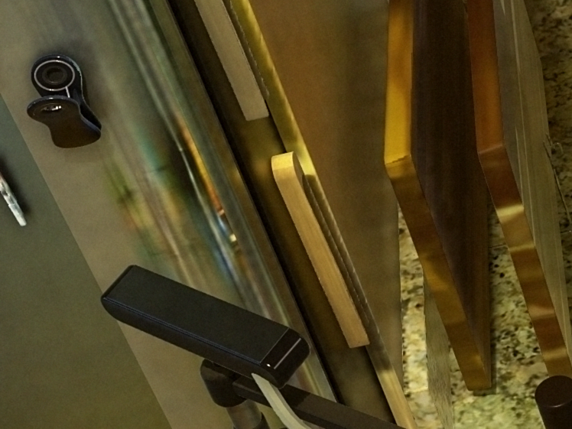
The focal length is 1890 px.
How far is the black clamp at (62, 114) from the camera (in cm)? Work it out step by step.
Actual size ~ 6.8 cm
Endpoints: (40, 58), (75, 147)
Size in pixels = sqrt((75 - 40)**2 + (147 - 58)**2) = 96 px
Distance = focal length * actual size / size in pixels = 1890 * 6.8 / 96 = 133.9 cm
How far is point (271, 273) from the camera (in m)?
1.425
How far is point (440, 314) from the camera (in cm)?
174.7
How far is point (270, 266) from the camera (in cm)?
142.4
